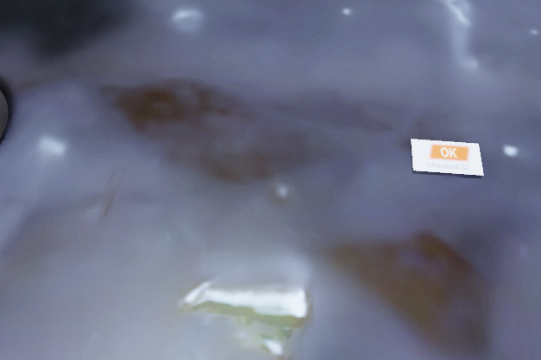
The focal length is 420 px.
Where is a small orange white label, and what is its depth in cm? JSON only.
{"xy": [445, 160], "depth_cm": 23.4}
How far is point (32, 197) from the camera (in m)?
0.218
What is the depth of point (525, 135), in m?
0.249
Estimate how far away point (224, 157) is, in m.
0.235
